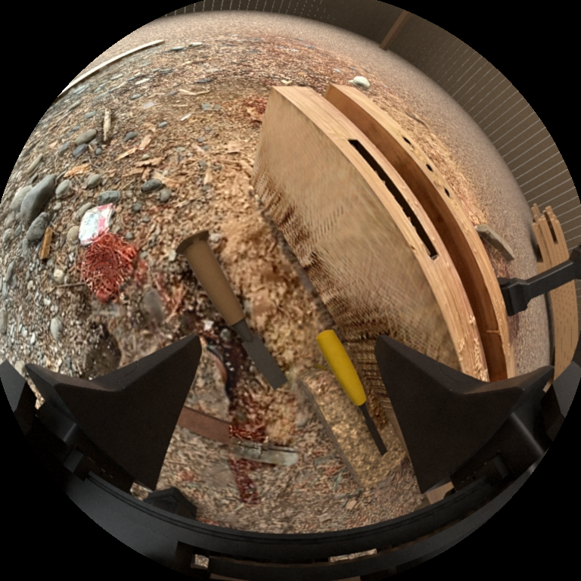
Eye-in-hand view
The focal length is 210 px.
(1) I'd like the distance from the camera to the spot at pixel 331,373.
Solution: Depth: 0.243 m.
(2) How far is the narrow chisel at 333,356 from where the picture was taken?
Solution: Around 0.224 m.
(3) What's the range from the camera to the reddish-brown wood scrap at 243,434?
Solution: 0.231 m.
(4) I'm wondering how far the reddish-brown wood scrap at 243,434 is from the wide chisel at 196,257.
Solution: 0.240 m or so.
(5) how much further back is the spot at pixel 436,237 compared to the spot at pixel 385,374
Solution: 0.045 m more distance.
